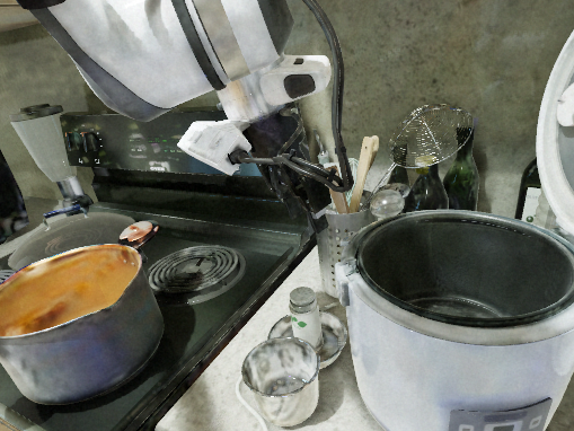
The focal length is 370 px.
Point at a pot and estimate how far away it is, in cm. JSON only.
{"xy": [87, 293], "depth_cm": 68.1}
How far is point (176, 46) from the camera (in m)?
0.284
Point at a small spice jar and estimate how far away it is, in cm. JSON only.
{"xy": [308, 313], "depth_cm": 57.7}
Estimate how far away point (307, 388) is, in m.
0.474
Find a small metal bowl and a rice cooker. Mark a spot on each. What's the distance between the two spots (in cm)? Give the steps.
Small metal bowl: pixel (285, 390), depth ≈ 56.0 cm
Rice cooker: pixel (511, 282), depth ≈ 51.0 cm
Offset across the image ≈ 35.0 cm
Depth offset = 56.0 - 51.0 = 5.0 cm
Distance = √(offset across the image² + depth offset²) = √(35.0² + 5.0²) = 35.4 cm
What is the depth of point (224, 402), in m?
0.558
